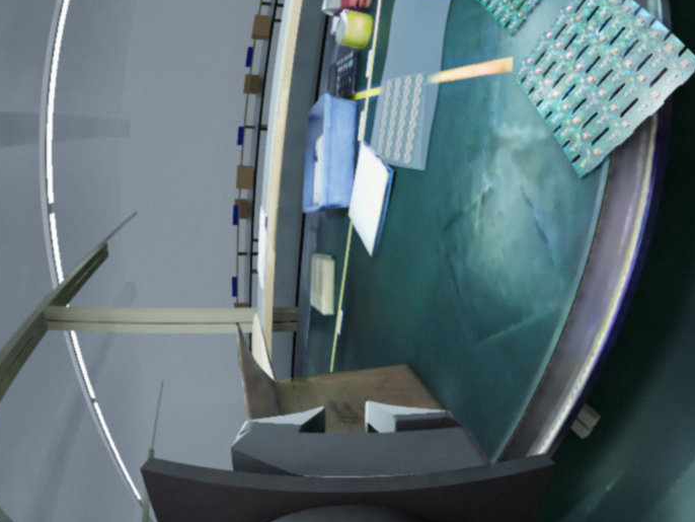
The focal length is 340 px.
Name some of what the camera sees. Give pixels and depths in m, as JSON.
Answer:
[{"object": "green circuit board panel", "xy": [567, 64], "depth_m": 0.212}, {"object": "blue bin", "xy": [342, 130], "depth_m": 0.678}]

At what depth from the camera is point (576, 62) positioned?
7.97 inches

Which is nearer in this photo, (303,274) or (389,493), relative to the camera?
(389,493)

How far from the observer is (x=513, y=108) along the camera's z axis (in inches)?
11.23

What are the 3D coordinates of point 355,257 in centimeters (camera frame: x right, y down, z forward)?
(1.5, -0.6, 69.4)

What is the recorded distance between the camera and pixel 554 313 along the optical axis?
0.248 m

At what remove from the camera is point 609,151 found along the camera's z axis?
0.190m

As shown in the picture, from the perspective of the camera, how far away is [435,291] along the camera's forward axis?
42.4 cm

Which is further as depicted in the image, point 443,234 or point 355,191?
point 355,191

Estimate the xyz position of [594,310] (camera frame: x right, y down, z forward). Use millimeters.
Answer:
(230, 45, 258)

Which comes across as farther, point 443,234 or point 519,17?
point 443,234

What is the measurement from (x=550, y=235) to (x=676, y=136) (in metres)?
0.841

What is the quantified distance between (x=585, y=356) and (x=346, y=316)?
527mm

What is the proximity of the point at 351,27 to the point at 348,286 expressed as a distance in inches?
21.62

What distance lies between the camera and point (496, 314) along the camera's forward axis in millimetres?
317

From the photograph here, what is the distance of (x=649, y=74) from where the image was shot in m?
0.144

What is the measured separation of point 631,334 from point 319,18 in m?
1.459

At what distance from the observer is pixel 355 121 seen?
2.239 ft
